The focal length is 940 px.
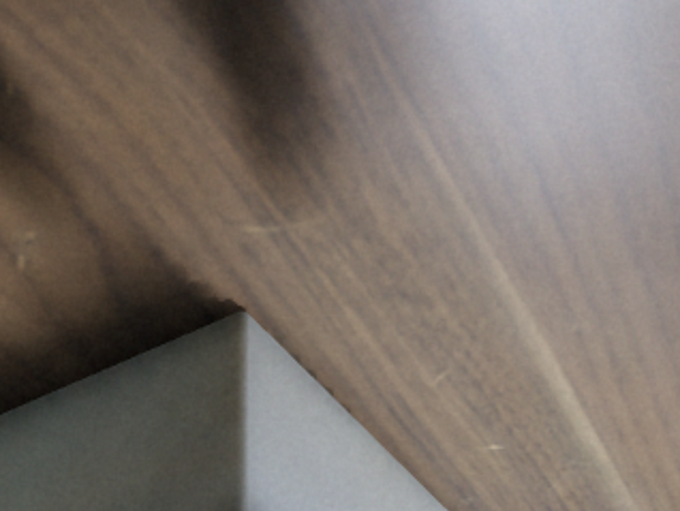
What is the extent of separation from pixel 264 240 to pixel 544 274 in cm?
6.7

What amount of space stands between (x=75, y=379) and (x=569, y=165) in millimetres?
134

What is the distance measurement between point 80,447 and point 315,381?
0.203ft

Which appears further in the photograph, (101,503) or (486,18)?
(101,503)

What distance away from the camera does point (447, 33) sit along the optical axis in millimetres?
174

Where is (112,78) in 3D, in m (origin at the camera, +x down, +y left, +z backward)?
(-0.033, 0.043, -0.176)

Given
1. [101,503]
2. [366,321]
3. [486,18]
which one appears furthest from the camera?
[366,321]

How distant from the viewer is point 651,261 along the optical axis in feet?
0.732

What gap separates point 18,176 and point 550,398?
15.3 centimetres

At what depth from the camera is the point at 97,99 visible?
7.04 inches

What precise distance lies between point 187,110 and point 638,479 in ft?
0.634

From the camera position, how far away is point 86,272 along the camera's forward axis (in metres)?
0.213

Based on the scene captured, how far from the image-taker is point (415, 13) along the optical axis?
0.171 metres

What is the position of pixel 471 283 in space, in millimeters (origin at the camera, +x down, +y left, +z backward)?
(7, -31, -224)

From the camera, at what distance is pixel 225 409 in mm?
207

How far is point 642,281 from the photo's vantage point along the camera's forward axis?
0.747 feet

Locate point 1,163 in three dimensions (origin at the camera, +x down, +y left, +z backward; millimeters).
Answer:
(-19, 69, -188)

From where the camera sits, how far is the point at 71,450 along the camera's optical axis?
8.85 inches

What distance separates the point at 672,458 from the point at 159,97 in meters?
0.195

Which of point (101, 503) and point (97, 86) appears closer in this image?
point (97, 86)

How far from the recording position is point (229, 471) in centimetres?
19.5

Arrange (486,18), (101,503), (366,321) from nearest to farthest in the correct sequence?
1. (486,18)
2. (101,503)
3. (366,321)
